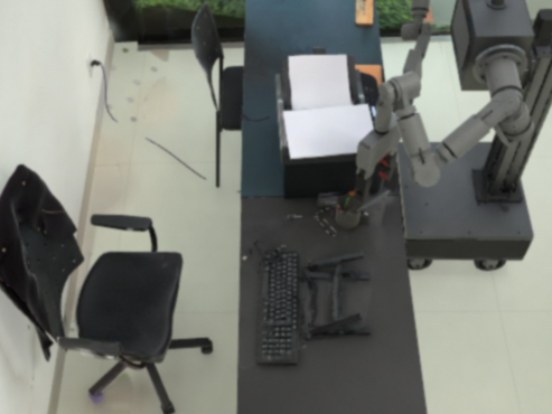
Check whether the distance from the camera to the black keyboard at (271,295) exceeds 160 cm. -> yes
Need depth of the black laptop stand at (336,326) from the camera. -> 238 cm
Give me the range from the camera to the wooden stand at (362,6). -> 335 cm
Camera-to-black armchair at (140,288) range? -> 281 cm
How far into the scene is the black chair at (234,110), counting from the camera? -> 340 cm
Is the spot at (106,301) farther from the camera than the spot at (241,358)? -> yes
